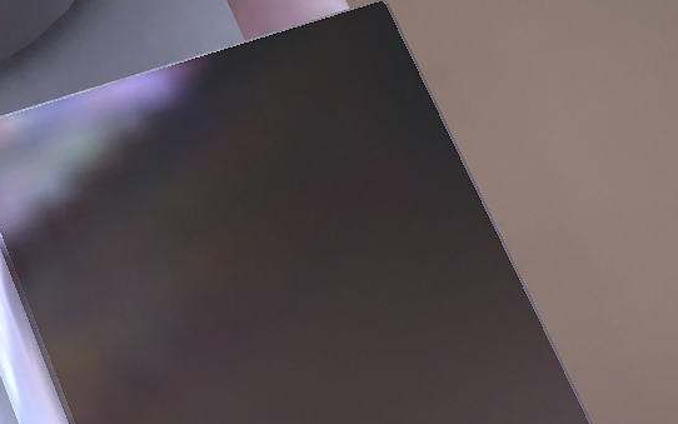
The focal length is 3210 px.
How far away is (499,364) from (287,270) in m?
0.044

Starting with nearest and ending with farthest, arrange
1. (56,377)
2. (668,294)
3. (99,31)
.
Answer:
(56,377), (99,31), (668,294)

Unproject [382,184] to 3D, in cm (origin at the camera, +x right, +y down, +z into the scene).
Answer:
(0.8, -0.5, 61.2)

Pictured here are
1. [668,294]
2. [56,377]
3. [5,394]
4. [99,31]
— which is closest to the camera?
[56,377]

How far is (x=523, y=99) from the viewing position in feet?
4.196

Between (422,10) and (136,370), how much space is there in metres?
0.724

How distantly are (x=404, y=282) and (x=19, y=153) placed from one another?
3.09 inches

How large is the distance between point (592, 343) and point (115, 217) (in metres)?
0.631

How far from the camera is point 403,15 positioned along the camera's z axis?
1299 mm

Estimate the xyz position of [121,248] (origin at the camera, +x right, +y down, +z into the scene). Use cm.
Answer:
(-4.1, 0.7, 60.3)

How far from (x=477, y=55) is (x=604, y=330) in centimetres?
13.5

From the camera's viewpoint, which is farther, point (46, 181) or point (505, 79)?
point (505, 79)

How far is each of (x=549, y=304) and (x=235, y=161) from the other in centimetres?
62.5

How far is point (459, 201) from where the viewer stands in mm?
610

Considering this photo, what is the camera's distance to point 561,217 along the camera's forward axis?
4.101ft

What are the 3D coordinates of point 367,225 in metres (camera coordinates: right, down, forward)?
(0.005, 0.003, 0.607)

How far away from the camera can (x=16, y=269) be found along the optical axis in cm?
60.0

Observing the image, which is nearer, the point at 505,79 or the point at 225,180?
the point at 225,180

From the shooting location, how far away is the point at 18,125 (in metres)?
0.617

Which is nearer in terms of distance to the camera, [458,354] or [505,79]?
[458,354]

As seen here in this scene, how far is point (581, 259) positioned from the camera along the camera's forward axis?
1.240m

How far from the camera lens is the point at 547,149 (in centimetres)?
126.6

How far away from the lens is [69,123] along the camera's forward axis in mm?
618
